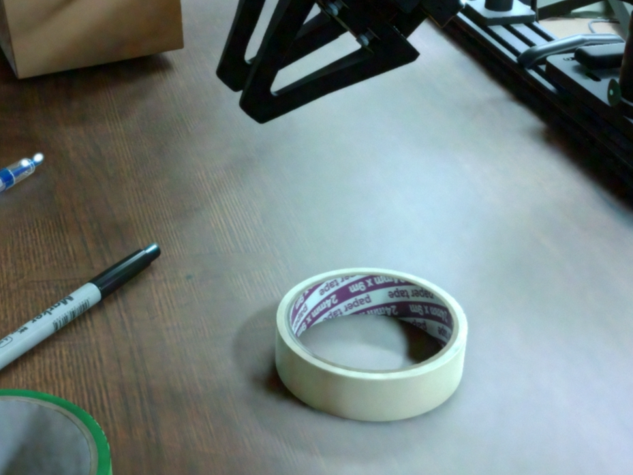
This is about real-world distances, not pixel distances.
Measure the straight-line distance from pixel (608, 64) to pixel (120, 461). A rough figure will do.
Around 45 cm.
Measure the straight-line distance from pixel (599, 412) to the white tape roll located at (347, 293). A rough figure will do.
Around 13 cm.
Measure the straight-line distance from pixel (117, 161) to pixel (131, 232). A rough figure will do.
Around 9 cm.
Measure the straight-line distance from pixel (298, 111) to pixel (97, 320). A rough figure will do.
Around 28 cm.
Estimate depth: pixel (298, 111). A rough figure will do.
The camera is 75 cm from pixel (298, 111).
